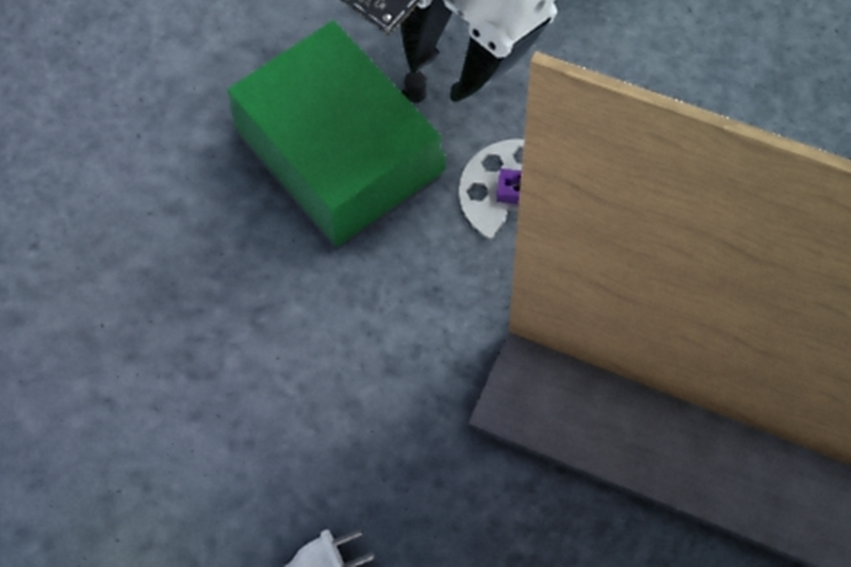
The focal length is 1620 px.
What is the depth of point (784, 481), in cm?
76.8
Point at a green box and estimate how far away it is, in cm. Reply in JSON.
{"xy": [353, 160], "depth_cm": 82.2}
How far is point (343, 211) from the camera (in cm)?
81.7
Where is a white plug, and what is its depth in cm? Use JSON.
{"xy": [318, 553], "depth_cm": 75.1}
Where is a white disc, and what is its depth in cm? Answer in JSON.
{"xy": [486, 220], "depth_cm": 84.9}
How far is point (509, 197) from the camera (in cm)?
84.8
